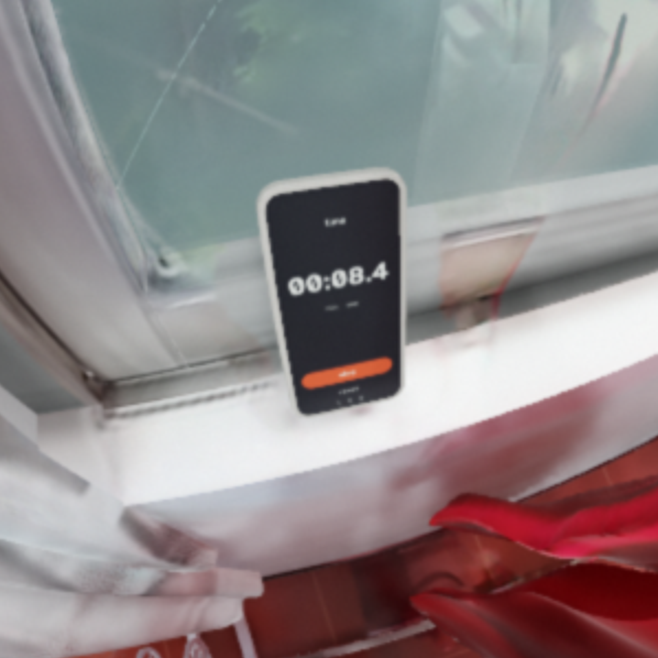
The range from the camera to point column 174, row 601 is 19.8 inches.
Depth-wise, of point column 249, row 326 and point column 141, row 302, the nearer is point column 141, row 302.
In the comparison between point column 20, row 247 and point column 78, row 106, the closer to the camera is point column 78, row 106.
